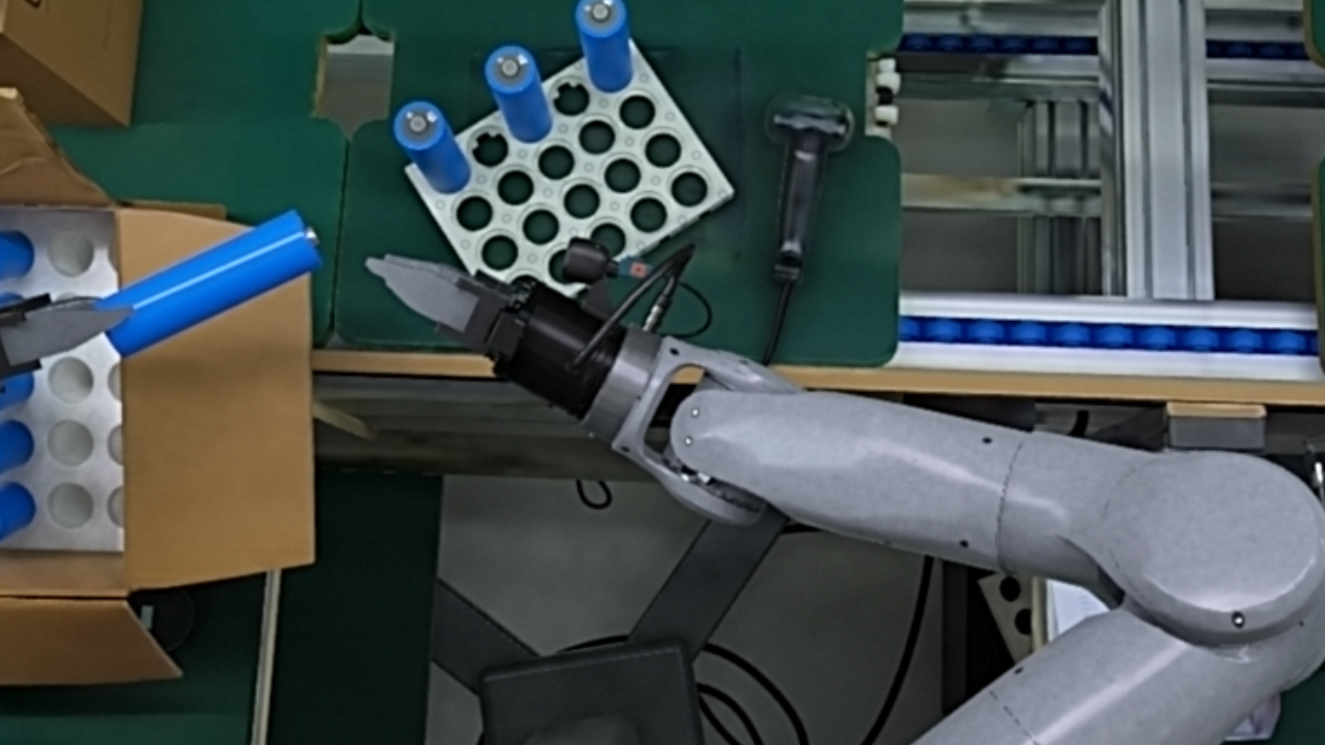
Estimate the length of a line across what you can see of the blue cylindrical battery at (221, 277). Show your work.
Physical size: about 14.0 cm
Edges: (104, 332), (315, 235)
Size in the image = sqrt((315 - 104)^2 + (332 - 235)^2) = 232 px
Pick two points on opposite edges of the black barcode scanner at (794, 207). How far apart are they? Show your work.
Physical size: about 15.6 cm
Edges: (783, 280), (813, 97)
Size in the image = sqrt((813 - 783)^2 + (280 - 97)^2) = 185 px
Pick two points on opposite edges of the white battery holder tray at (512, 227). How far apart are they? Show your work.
Physical size: about 23.2 cm
Edges: (458, 253), (680, 112)
Size in the image = sqrt((680 - 458)^2 + (253 - 112)^2) = 263 px
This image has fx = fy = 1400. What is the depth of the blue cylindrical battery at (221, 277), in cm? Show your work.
Distance from the camera = focal length * physical size / size in the image = 1400 * 14.0 / 232 = 84.5 cm
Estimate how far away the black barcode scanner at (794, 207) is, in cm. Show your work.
Distance from the camera = focal length * physical size / size in the image = 1400 * 15.6 / 185 = 118.1 cm
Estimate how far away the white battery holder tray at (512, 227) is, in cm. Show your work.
Distance from the camera = focal length * physical size / size in the image = 1400 * 23.2 / 263 = 123.5 cm
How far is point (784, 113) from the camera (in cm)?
117.9
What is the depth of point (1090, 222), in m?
1.717
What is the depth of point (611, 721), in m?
1.633
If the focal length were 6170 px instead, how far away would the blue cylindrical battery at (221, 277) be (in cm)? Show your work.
Distance from the camera = focal length * physical size / size in the image = 6170 * 14.0 / 232 = 372.3 cm
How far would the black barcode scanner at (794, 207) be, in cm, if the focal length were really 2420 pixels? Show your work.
Distance from the camera = focal length * physical size / size in the image = 2420 * 15.6 / 185 = 204.1 cm
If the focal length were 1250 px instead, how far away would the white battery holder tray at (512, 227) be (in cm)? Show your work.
Distance from the camera = focal length * physical size / size in the image = 1250 * 23.2 / 263 = 110.3 cm
